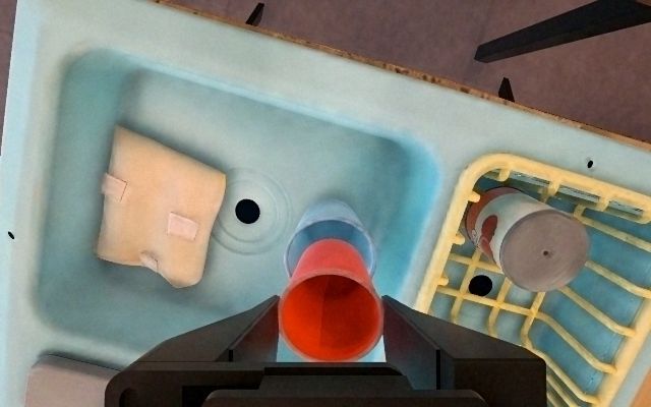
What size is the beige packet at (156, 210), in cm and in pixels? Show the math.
Real size ~ 8.2 cm
Opposite edges: (141, 266), (173, 149)
Apparent size = sqrt((173 - 141)**2 + (266 - 149)**2) = 121 px
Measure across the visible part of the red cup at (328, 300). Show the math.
Real size ~ 3.9 cm
Opposite edges: (279, 300), (381, 300)
Apparent size = 381 - 279 = 102 px
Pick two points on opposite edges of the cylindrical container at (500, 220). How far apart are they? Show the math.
Real size ~ 4.2 cm
Opposite edges: (478, 247), (524, 193)
Apparent size = sqrt((524 - 478)**2 + (247 - 193)**2) = 71 px
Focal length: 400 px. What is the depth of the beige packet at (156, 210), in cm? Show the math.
Distance = focal length * real size / apparent size = 400 * 8.2 / 121 = 27.1 cm
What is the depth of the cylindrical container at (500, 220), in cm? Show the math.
Distance = focal length * real size / apparent size = 400 * 4.2 / 71 = 23.7 cm
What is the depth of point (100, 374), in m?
0.235
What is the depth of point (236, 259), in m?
0.287
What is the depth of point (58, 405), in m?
0.239
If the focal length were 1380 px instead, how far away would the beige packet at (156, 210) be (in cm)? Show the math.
Distance = focal length * real size / apparent size = 1380 * 8.2 / 121 = 93.5 cm
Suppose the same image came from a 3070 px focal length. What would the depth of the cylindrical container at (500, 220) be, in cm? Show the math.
Distance = focal length * real size / apparent size = 3070 * 4.2 / 71 = 181.6 cm
